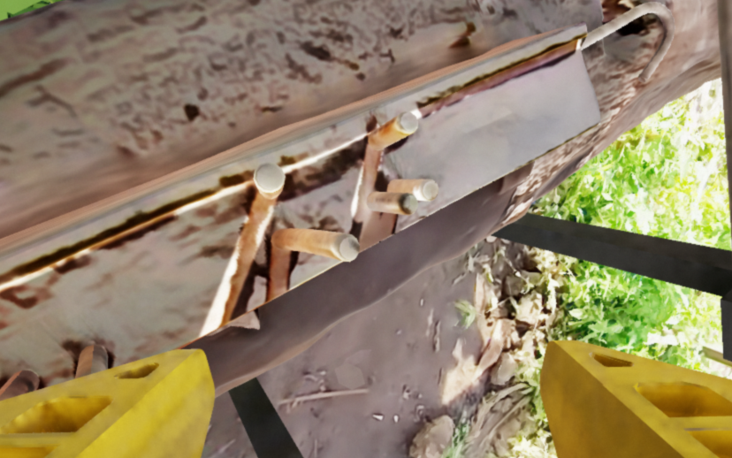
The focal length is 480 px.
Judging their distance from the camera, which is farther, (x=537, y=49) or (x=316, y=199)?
(x=537, y=49)

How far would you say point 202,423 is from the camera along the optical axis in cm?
9.4

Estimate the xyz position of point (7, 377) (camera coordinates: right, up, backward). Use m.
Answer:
(-0.122, -0.051, -0.165)

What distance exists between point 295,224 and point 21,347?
10.4 centimetres

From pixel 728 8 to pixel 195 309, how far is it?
0.256m

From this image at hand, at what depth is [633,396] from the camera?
67 mm

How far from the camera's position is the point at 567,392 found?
8.4 cm

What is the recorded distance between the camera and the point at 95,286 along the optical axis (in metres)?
0.175

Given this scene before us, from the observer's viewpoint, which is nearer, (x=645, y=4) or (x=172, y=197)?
(x=172, y=197)

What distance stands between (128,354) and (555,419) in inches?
6.05

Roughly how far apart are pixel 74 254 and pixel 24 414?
0.371ft

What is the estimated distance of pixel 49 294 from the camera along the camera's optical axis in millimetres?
168

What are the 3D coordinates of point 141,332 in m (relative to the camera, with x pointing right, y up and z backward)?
(-0.084, -0.039, -0.181)

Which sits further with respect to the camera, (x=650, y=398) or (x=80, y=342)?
(x=80, y=342)

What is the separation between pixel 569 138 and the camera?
0.266 metres

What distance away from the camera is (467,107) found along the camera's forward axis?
0.237 metres

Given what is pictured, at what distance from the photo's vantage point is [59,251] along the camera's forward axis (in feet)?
0.542
